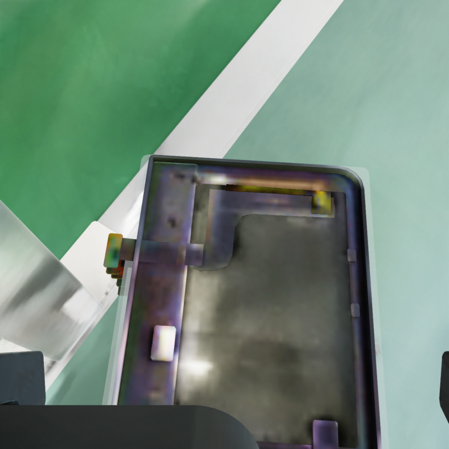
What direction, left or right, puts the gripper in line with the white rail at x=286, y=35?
My answer: right.
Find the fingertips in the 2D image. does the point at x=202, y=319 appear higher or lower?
In the 2D image, the point at x=202, y=319 appears higher than the fingertips.
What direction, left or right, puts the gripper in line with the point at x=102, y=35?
My answer: left.
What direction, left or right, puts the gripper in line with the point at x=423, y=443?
My answer: right.
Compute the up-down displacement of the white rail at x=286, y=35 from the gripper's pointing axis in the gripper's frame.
Around 0.167m up, I think.
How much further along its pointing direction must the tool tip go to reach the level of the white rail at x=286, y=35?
About 0.343m.
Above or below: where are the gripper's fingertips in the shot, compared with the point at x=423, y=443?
In the shot, the gripper's fingertips are above the point at x=423, y=443.
